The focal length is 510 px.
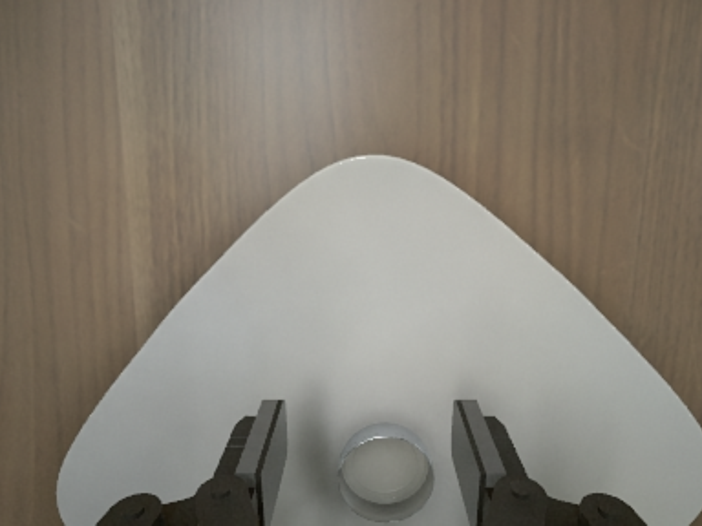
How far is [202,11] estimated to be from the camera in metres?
0.189

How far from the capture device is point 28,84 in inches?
7.74

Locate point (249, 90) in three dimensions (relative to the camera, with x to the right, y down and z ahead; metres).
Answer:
(-0.038, -0.065, 0.194)

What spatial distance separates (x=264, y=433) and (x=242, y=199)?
95 millimetres

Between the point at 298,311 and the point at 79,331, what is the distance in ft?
0.309

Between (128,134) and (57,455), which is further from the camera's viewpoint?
(57,455)

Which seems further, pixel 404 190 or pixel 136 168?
pixel 136 168

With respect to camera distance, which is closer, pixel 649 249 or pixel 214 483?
pixel 214 483

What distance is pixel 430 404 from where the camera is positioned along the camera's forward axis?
212 millimetres

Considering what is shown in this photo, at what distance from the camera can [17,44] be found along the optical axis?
19.4cm

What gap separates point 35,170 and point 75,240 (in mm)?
30

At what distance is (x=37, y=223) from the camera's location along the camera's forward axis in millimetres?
207

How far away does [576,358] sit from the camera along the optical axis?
19.8cm

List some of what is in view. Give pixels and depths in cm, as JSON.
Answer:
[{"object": "round lid", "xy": [370, 466], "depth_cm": 21.6}]

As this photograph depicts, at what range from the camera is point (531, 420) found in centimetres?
21.0

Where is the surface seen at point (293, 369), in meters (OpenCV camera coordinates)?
(-0.023, 0.044, 0.210)

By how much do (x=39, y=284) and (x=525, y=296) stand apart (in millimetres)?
194

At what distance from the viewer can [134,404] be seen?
201mm
